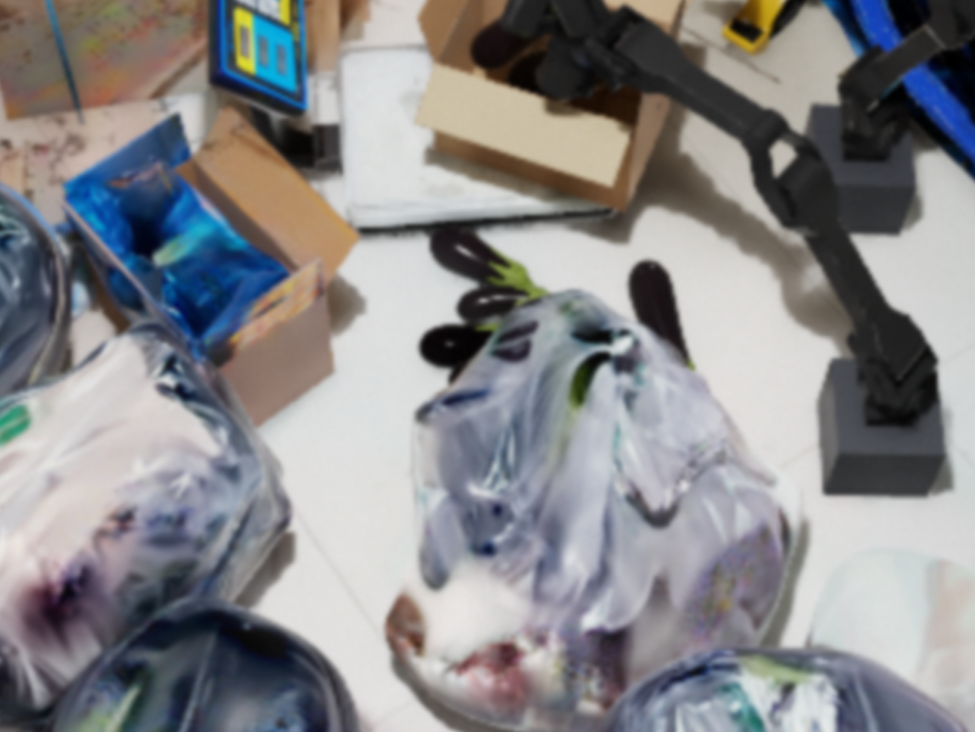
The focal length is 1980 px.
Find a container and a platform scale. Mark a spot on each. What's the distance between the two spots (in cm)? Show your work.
Container: pixel (185, 213), depth ≈ 265.3 cm
Platform scale: pixel (378, 194), depth ≈ 277.9 cm
Difference across the image ≈ 25.2 cm
Depth difference = 277.9 - 265.3 = 12.6 cm
Distance = √(difference across the image² + depth difference²) = √(25.2² + 12.6²) = 28.2 cm
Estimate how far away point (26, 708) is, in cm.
223.7
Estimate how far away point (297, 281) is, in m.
2.469
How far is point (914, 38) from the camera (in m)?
2.539
